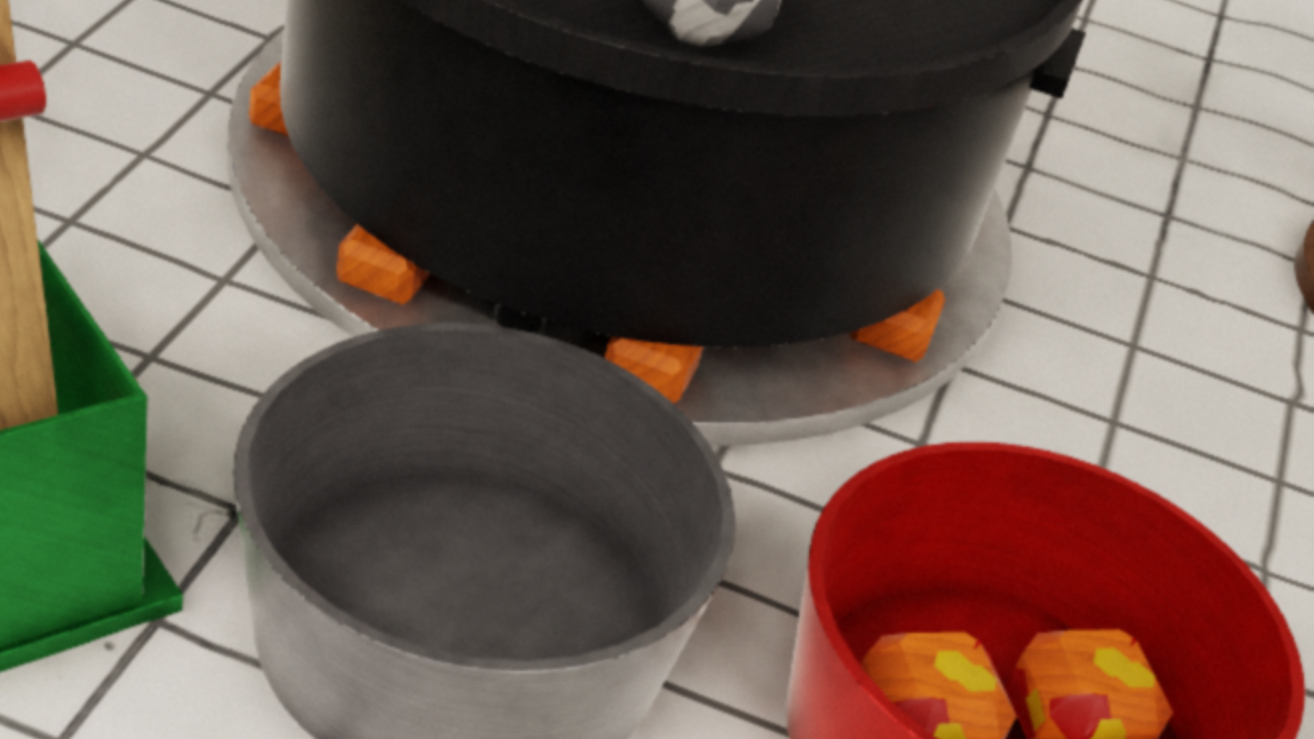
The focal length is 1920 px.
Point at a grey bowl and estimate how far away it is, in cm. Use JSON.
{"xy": [519, 533], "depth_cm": 45.9}
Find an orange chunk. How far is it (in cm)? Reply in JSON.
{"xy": [1104, 681], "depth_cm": 42.0}
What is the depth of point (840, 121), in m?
0.458
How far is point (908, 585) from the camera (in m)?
0.465
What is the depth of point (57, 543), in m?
0.398
